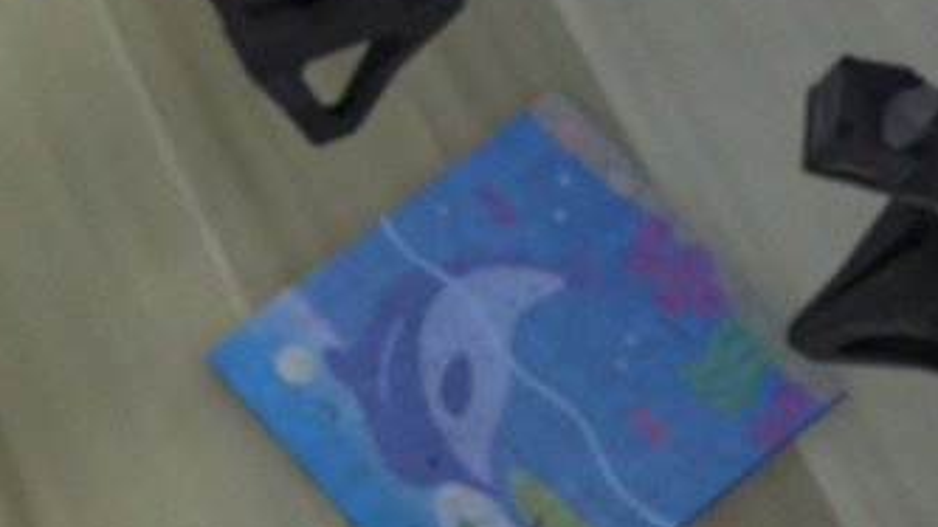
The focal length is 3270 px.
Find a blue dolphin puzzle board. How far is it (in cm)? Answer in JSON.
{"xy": [750, 308], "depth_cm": 104.3}
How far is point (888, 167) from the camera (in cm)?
83.6
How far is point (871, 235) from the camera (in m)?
0.92
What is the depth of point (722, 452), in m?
1.02
